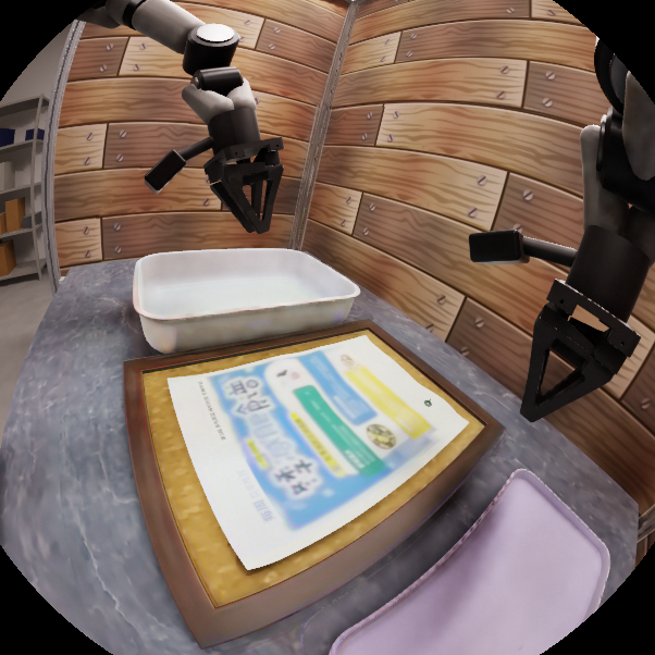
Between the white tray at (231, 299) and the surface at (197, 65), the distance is 0.38 m.
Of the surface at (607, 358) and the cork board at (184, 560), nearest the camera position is the surface at (607, 358).
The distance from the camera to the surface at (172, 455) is 0.19 m.
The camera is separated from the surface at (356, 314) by 0.54 m.
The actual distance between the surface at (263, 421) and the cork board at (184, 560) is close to 0.15 m.
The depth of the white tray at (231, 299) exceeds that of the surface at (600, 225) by 0.37 m.
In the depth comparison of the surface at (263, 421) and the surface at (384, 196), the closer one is the surface at (263, 421).
